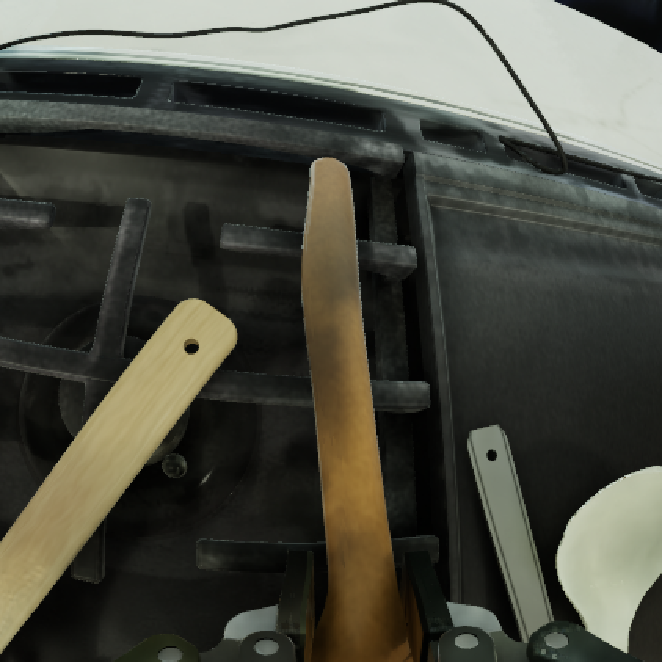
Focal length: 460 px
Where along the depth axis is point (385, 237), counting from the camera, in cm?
22.7cm
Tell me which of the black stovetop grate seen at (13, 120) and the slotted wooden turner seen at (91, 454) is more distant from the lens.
the black stovetop grate
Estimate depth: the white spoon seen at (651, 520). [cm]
16.9cm
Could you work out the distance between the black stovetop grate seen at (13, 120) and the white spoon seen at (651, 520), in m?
0.366m
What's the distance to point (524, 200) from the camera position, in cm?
23.4cm
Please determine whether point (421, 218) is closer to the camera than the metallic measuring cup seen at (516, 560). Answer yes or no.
no
